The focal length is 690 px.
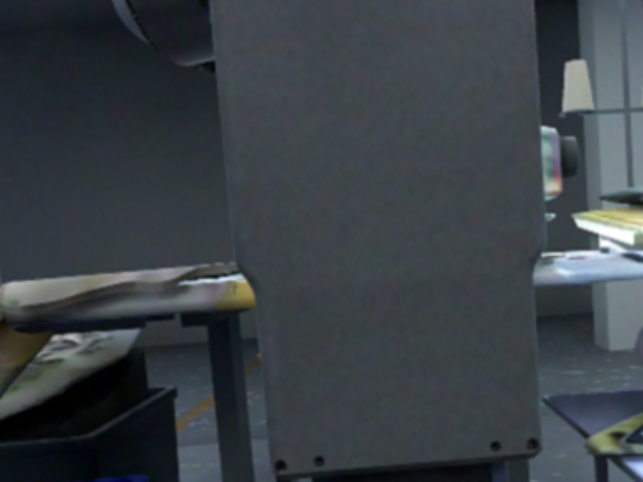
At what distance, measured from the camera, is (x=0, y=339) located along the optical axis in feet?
3.560

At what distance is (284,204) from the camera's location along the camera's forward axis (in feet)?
1.341

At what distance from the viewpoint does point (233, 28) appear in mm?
414

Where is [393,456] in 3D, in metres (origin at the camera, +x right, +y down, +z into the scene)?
(0.042, 0.127, 0.399)

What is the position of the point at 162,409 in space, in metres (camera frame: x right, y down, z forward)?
(-0.413, 0.451, 1.900)

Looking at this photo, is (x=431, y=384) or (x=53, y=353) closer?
(x=431, y=384)

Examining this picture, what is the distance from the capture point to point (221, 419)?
131.3cm

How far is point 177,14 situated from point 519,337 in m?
0.373

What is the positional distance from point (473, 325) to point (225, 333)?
96.5 cm

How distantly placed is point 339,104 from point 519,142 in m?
0.105

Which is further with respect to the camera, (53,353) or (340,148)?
(53,353)

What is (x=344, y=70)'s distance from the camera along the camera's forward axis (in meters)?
0.407

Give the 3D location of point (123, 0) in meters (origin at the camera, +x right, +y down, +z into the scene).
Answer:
(-0.150, -0.185, 0.601)

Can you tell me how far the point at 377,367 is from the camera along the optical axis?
0.401m

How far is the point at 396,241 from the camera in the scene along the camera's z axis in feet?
1.318

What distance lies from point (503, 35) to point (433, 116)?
0.199ft

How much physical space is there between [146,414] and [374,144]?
151.1 centimetres

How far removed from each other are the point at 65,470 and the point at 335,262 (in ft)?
4.176

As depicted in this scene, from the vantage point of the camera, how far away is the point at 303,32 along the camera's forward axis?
16.13 inches

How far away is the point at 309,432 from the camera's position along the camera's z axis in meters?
0.405
